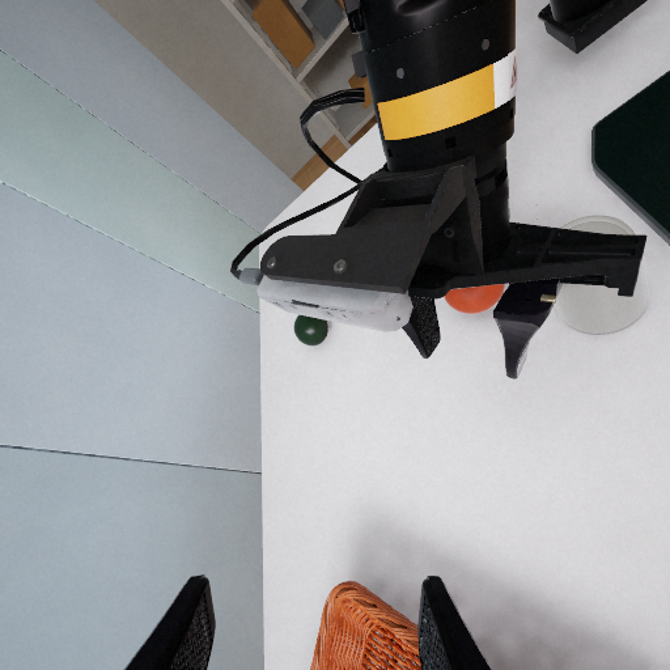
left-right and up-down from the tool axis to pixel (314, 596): Left: 0.018 m, down: 0.307 m
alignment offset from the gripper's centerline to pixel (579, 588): Right: 0.190 m, down: 0.157 m
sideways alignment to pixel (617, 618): Right: 0.204 m
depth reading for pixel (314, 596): 0.395 m
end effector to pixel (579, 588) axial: 0.121 m
